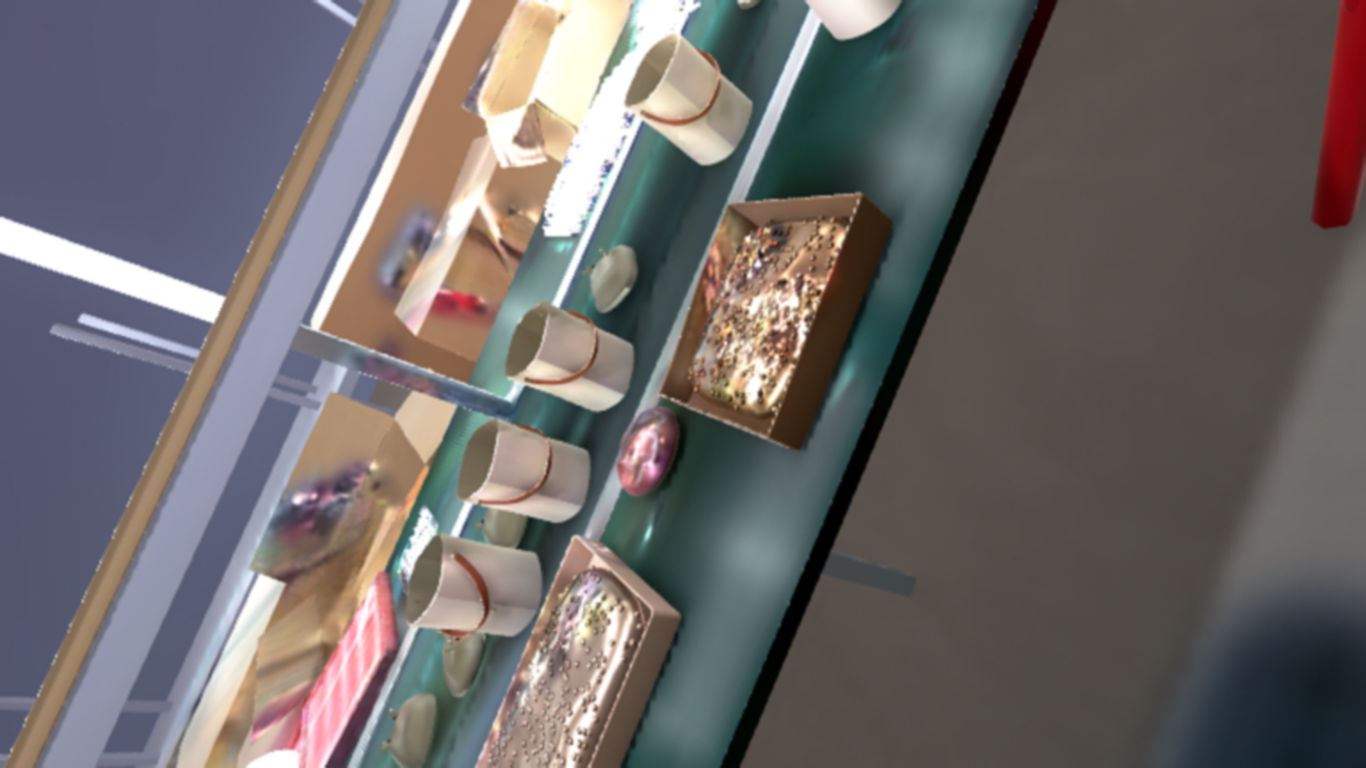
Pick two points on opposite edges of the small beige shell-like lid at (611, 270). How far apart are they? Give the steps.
Real span ≈ 8.6 cm
Edge pixels: (603, 249), (622, 298)
Span in pixels = √((622 - 603)² + (298 - 249)²) = 53 px
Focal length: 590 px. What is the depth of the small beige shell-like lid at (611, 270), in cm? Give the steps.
Depth = focal length × real span / span in pixels = 590 × 8.6 / 53 = 95.7 cm
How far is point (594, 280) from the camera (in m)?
0.95
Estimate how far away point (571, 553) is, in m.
0.73
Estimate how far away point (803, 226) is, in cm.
61.1
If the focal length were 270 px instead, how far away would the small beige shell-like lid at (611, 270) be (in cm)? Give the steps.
Depth = focal length × real span / span in pixels = 270 × 8.6 / 53 = 43.8 cm
